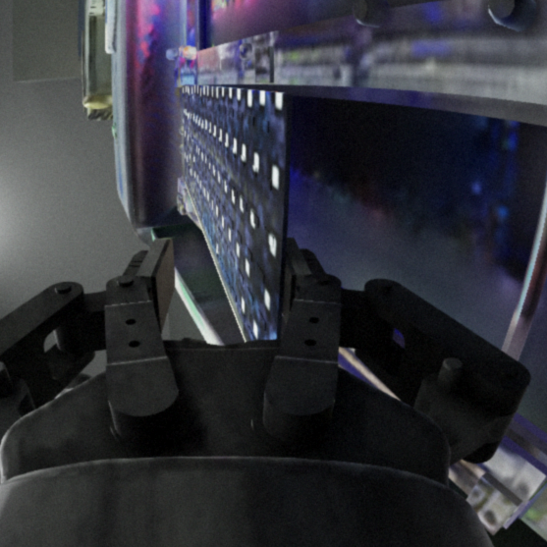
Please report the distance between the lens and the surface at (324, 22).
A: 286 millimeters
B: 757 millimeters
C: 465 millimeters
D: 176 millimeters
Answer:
D
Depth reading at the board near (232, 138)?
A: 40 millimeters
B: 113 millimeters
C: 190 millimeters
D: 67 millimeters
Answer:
C
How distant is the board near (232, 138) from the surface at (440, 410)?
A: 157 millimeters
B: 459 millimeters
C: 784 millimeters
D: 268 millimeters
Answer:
A
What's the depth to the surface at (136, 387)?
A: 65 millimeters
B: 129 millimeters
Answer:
A
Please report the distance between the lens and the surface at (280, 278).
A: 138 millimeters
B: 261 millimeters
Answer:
A
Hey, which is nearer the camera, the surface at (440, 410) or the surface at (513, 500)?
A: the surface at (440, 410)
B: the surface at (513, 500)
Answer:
A
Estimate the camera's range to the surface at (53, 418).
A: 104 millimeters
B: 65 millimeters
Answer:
B
